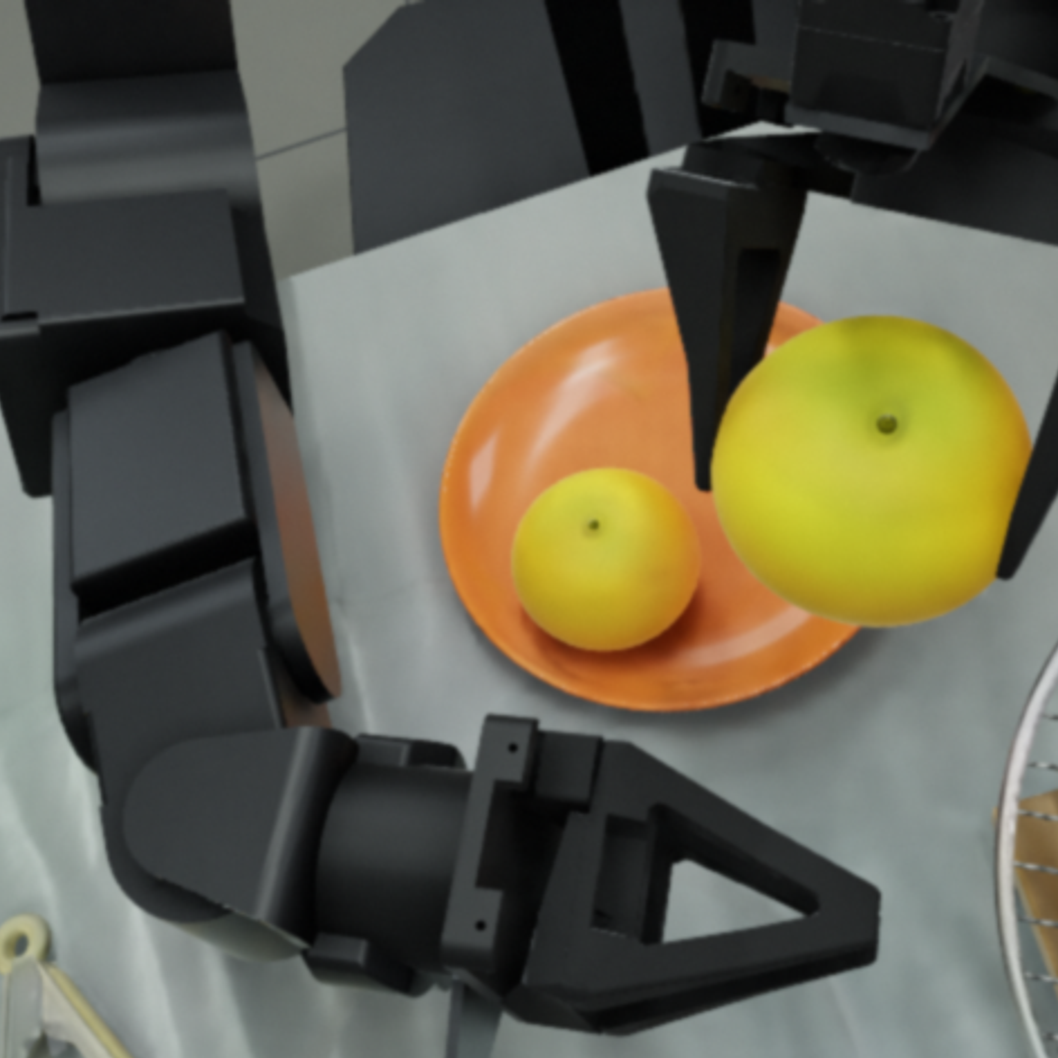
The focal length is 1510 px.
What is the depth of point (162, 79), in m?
0.654
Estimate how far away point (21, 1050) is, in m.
0.586
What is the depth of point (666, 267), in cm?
34.1
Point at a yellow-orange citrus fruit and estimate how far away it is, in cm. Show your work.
Location: (884, 514)
Opposite edges: (823, 618), (911, 318)
Size in the image = sqrt((911 - 823)**2 + (618 - 318)**2) = 313 px
Actual size ~ 7.2 cm
Depth = focal length * actual size / size in the image = 1510 * 7.2 / 313 = 34.7 cm
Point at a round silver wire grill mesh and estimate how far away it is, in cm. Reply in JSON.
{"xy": [1041, 689], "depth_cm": 41.3}
